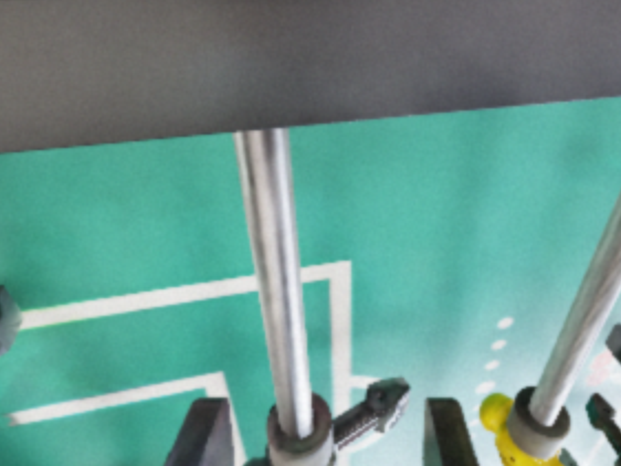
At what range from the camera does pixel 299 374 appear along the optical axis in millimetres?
184

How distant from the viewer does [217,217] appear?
22.8 centimetres

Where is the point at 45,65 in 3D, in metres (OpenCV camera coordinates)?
(-0.041, -0.028, 0.067)

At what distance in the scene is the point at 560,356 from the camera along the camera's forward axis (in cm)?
22.1

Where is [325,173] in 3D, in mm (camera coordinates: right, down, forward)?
(11, -35, 218)

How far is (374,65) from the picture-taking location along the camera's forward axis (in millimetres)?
72

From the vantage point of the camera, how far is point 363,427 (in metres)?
0.253

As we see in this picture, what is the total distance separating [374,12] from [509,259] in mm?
262

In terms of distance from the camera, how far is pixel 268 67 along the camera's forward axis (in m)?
0.070

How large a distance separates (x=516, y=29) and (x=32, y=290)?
10.22 inches

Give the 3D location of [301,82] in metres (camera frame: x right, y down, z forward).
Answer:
(-0.001, -0.029, 0.073)

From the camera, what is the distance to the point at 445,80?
0.076 m

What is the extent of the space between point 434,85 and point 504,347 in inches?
13.42

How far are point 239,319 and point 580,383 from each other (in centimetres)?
36.7

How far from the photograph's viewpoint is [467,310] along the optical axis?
315 mm

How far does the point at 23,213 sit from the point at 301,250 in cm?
13.7

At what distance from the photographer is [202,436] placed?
89mm
